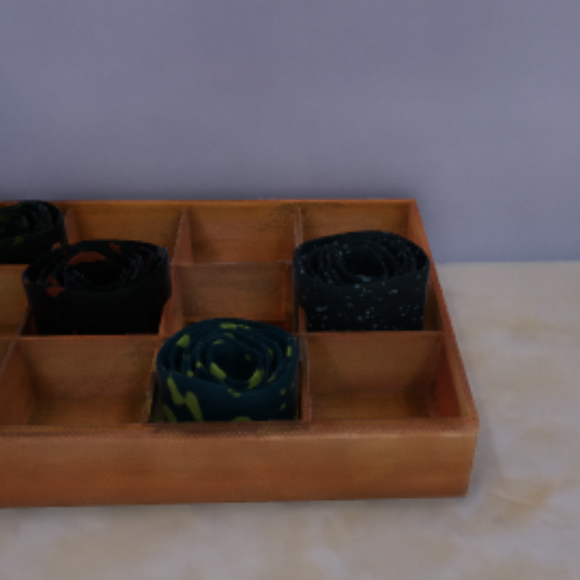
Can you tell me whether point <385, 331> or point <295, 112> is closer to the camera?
point <385, 331>
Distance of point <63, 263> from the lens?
52.8 cm
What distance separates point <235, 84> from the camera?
59.9 cm
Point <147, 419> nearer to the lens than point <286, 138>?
yes
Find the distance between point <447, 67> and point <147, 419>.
33.6 cm
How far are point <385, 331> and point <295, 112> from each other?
20.1 cm
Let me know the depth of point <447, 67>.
59.4 cm
